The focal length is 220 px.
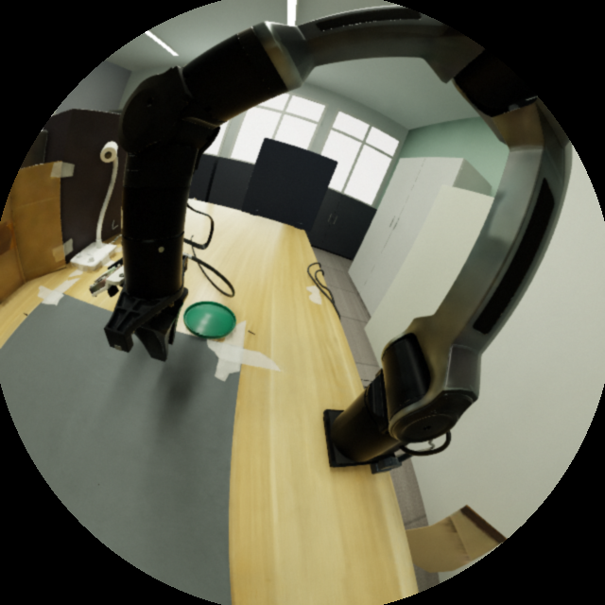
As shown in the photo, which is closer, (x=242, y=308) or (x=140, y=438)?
(x=140, y=438)

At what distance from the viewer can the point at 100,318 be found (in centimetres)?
23.1

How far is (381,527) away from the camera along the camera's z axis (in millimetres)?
136

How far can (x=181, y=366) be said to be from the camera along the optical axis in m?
0.242

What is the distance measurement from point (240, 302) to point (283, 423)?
0.800 feet

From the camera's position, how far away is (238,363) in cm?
28.5

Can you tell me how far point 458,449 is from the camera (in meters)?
0.685

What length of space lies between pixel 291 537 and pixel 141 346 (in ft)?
0.962

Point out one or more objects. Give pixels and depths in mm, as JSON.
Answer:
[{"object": "green lid", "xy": [216, 315], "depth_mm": 342}]

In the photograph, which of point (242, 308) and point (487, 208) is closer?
point (242, 308)

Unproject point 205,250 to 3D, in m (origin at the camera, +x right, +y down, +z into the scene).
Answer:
(-0.258, -0.137, 0.525)

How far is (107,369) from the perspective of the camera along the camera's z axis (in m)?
0.183

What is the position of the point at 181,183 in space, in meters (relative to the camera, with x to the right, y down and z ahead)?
(-0.086, -0.084, 0.120)

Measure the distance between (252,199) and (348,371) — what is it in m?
0.941

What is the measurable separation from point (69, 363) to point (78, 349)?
0.089ft

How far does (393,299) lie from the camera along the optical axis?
1.636 m

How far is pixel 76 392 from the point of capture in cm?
13.5

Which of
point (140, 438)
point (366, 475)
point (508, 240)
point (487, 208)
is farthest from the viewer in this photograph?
point (487, 208)
